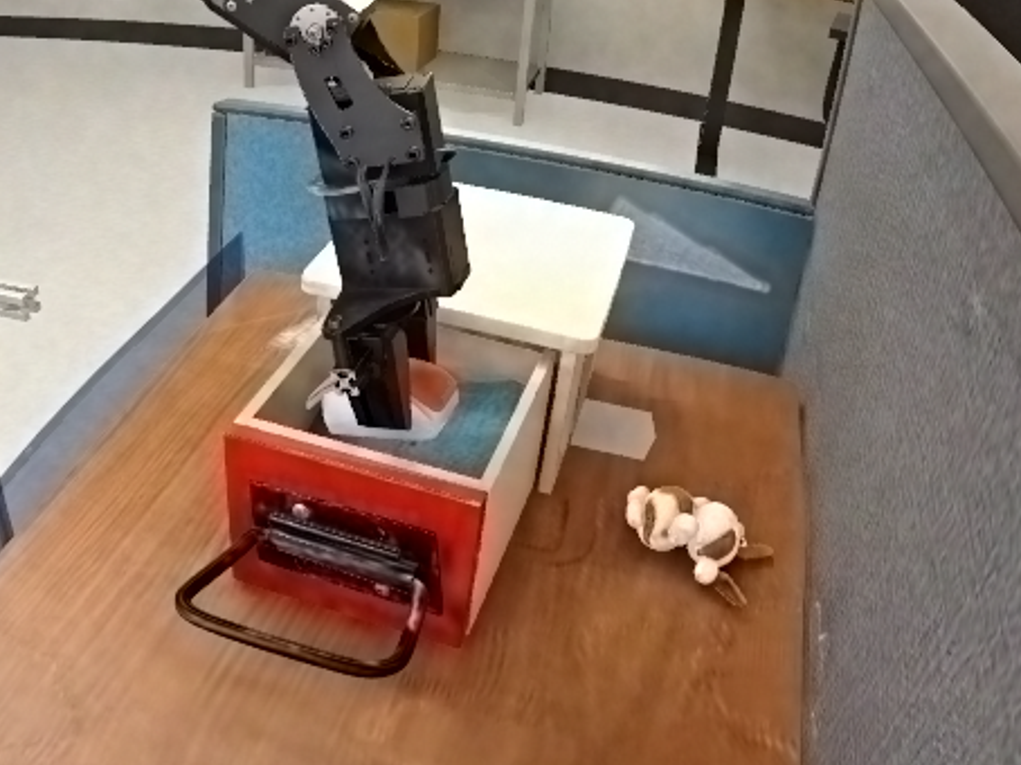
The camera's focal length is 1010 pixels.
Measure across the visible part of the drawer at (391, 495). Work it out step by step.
Physical span ≈ 14.1 cm
Edges: (223, 445), (512, 532)
Span in the image = sqrt((512 - 223)^2 + (532 - 445)^2) = 302 px
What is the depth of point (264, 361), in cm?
62.4
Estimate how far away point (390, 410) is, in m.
0.426
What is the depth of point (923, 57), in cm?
41.5
